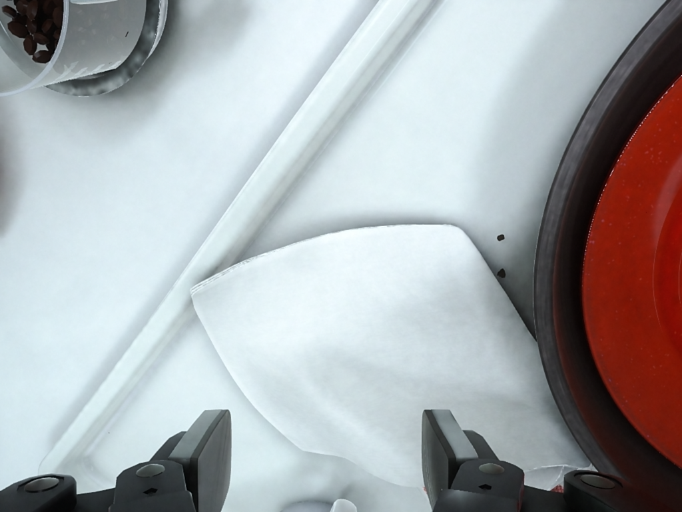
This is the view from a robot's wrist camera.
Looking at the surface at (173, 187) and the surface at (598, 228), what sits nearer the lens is the surface at (598, 228).
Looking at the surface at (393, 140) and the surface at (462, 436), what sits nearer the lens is the surface at (462, 436).
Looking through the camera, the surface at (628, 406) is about 276 mm away.
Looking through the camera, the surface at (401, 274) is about 287 mm away.
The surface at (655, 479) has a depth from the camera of 275 mm.
